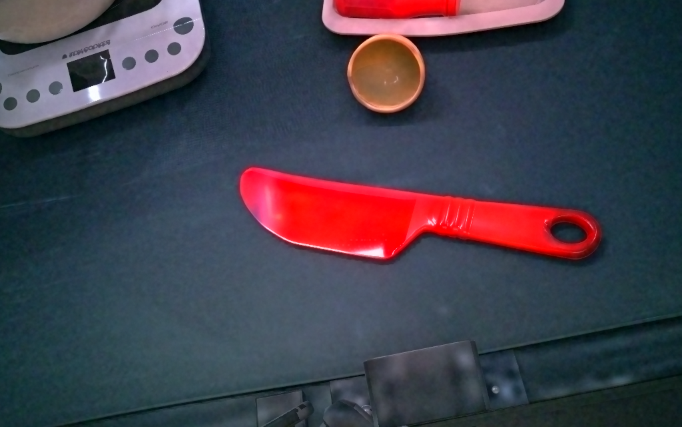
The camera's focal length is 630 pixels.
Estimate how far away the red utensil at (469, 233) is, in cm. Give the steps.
Real size ≈ 18.1 cm
Endpoints: (245, 203), (594, 250)
Size in the image = √((594 - 245)² + (250 - 203)²) = 352 px
Depth = focal length × real size / size in the image = 630 × 18.1 / 352 = 32.4 cm
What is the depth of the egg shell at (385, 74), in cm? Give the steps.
Real size ≈ 4.4 cm
Endpoints: (385, 33), (385, 112)
Size in the image = 112 - 33 = 79 px
Depth = focal length × real size / size in the image = 630 × 4.4 / 79 = 35.1 cm
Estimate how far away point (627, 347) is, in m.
0.28
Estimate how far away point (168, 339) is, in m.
0.32
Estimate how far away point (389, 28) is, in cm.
38.6
